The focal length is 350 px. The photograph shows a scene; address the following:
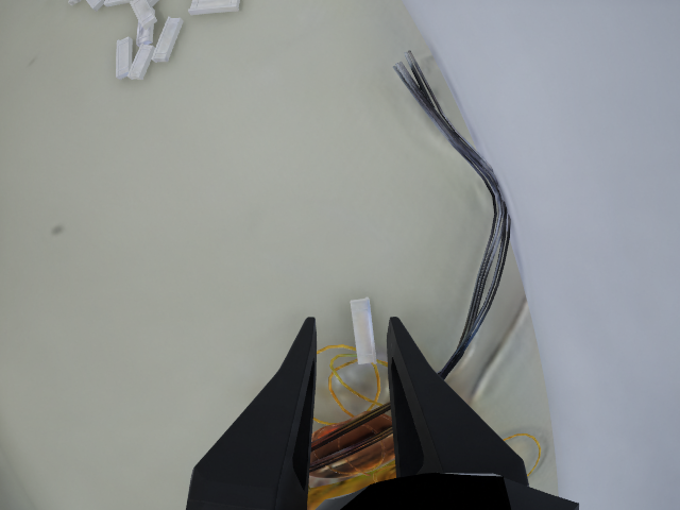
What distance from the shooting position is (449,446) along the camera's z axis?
6.8 centimetres

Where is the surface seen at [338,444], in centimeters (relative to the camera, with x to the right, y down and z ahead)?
(-0.1, 9.1, 15.1)

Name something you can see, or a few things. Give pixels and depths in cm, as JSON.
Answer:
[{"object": "white rectangular block", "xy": [361, 312], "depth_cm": 15.0}]

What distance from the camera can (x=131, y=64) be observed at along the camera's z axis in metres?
0.143

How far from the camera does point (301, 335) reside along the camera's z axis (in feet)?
0.376

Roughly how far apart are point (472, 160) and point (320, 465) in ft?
0.520

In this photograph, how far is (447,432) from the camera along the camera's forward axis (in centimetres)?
7.2

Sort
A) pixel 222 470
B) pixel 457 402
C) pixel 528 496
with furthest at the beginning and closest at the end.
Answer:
pixel 457 402
pixel 222 470
pixel 528 496

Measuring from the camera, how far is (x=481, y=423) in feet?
0.241

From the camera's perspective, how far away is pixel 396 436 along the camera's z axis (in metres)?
0.111

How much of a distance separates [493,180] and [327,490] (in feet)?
0.581

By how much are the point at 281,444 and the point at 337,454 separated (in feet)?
0.315

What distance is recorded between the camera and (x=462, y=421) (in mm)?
75

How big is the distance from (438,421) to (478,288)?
3.36 inches

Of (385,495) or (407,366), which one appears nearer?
(385,495)

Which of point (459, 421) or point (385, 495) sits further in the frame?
point (459, 421)

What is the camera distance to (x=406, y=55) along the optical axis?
0.453 feet

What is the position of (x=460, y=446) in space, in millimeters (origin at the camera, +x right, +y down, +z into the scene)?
(27, 43, 67)
